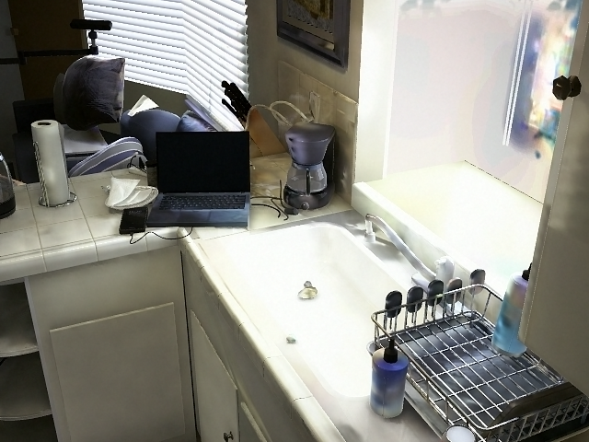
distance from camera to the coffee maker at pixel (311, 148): 7 ft
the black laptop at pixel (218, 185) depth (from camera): 8 ft
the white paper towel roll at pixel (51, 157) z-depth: 7 ft
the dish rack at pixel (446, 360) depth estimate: 5 ft
